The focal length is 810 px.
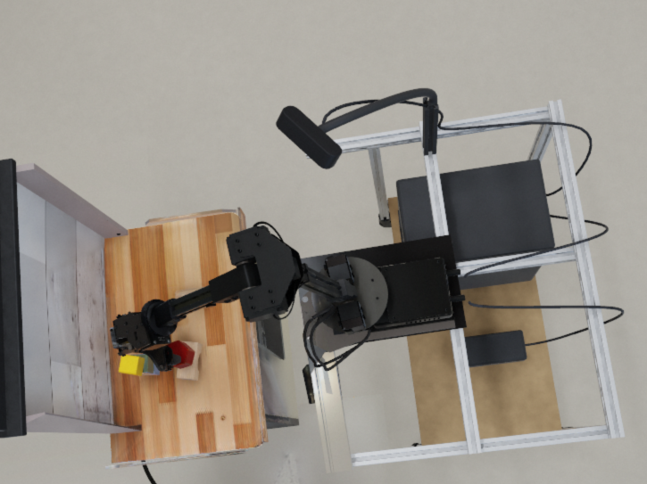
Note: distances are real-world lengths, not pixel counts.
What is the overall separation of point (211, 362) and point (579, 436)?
59.1 centimetres

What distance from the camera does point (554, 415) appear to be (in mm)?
1601

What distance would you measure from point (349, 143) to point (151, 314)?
1.681ft

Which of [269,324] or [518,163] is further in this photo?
[269,324]

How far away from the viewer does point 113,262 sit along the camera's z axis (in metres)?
1.394

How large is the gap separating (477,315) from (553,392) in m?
0.211

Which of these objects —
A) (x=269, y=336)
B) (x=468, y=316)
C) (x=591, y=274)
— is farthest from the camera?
(x=468, y=316)

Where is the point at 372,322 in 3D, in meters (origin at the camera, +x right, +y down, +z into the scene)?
(0.072, 0.117, 1.185)

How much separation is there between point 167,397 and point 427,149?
58.7 centimetres

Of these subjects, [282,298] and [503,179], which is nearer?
[282,298]

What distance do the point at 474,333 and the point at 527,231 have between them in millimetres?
339

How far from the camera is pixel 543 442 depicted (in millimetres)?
1231

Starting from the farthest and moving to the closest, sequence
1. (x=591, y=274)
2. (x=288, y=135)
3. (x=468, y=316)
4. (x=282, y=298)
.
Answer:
(x=468, y=316) → (x=591, y=274) → (x=288, y=135) → (x=282, y=298)

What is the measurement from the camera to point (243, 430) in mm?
1300

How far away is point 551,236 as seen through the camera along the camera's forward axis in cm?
138.4

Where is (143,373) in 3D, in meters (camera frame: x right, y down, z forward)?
(-0.291, 0.213, 1.299)

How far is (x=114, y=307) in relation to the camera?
1.375 metres

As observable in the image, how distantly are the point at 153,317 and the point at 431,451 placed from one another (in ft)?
1.634

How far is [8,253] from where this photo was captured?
3.366ft

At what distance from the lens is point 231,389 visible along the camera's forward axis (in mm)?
1318

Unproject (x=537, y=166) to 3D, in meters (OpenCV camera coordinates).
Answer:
(0.368, -0.130, 1.415)

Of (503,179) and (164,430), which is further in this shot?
(503,179)

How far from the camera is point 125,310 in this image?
53.99 inches
